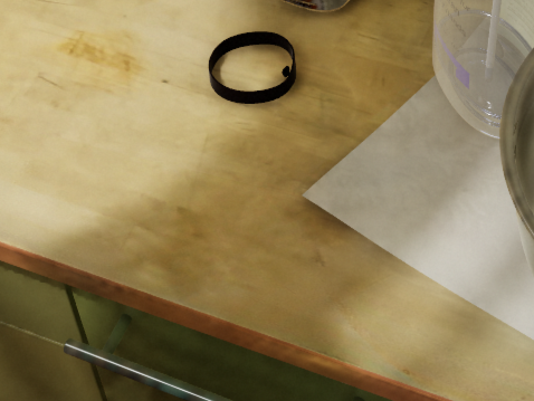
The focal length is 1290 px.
Operator: How wide does the black band @ <289, 83> measure in metres? No need to be exact.
Robot: Roughly 0.06 m
